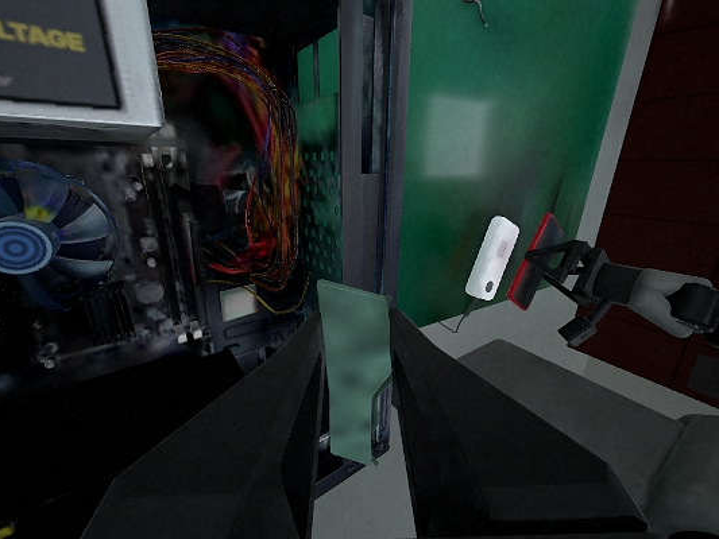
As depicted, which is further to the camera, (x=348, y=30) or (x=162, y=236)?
(x=162, y=236)

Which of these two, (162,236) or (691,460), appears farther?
(691,460)

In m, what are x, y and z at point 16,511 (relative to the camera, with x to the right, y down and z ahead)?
(-0.179, 0.126, 0.162)

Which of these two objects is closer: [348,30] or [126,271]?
[348,30]

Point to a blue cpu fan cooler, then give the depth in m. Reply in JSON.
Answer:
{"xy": [38, 245], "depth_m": 0.174}

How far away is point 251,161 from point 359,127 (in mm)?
157

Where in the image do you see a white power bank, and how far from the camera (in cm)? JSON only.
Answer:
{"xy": [499, 227], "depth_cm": 56.6}

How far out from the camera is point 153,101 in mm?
123

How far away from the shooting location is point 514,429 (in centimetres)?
5.0

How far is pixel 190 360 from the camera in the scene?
11.29 inches

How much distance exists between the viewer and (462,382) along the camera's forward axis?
2.52 inches

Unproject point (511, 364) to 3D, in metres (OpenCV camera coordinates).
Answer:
(0.257, 0.161, 0.549)

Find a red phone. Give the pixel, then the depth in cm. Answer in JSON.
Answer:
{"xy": [525, 293], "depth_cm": 57.0}

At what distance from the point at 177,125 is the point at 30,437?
242mm

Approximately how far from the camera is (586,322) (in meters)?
0.475

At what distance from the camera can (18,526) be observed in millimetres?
216

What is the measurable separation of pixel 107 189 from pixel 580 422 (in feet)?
1.899

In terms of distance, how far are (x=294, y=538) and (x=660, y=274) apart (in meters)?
0.570

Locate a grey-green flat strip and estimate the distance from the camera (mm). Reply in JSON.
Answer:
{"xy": [354, 353], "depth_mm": 120}

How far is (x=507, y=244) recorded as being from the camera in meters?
0.594

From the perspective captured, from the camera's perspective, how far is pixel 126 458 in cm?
19.2
